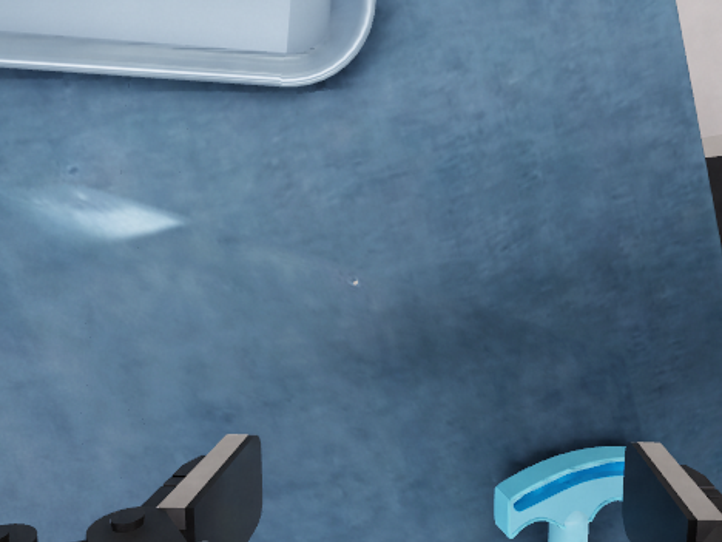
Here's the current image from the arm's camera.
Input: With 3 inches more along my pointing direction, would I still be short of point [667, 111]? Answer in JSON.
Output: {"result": true}
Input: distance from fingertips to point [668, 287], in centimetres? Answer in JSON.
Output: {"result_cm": 14.8}
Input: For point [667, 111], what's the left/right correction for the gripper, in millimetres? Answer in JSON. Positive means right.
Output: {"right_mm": 88}
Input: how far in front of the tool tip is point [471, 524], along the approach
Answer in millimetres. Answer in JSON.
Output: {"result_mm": 96}
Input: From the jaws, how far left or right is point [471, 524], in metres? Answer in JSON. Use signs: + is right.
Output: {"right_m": 0.011}
